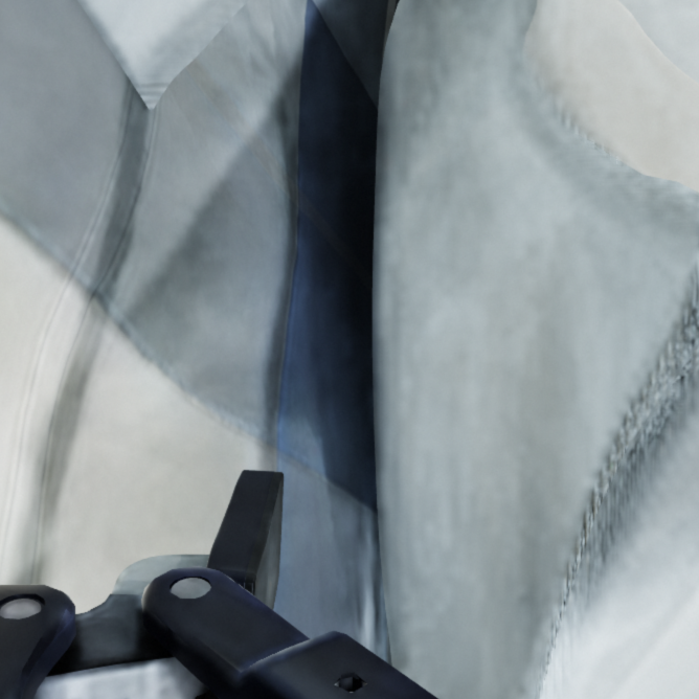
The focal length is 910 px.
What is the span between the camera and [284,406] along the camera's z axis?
0.252m

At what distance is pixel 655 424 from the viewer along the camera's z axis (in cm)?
10.5

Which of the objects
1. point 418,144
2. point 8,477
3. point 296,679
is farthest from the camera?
point 418,144

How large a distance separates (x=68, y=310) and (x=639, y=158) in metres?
0.102

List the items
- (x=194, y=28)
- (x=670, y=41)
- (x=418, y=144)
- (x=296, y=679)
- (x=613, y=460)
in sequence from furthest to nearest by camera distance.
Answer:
(x=670, y=41) > (x=418, y=144) > (x=194, y=28) > (x=613, y=460) > (x=296, y=679)

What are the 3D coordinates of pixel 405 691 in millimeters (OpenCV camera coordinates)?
(5, 33, 86)

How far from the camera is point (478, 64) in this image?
0.220 m

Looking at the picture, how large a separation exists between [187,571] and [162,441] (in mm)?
93

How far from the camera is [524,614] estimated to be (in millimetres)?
151

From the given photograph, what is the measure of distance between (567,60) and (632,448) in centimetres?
10.8

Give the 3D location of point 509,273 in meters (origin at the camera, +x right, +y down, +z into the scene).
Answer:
(0.029, -0.014, 0.167)

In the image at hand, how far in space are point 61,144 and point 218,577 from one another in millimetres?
92

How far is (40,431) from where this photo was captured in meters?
0.161

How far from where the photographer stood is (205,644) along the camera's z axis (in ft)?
0.323

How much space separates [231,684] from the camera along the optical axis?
0.093m

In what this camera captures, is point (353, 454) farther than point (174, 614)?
Yes

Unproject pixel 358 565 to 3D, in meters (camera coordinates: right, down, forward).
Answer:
(0.003, 0.063, 0.264)

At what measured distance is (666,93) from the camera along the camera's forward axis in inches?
7.66

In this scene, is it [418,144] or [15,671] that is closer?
[15,671]

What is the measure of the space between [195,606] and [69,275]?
3.24 inches

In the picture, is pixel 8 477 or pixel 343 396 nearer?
pixel 8 477

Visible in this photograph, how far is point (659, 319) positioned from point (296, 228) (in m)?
0.177

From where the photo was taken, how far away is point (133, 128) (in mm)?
194
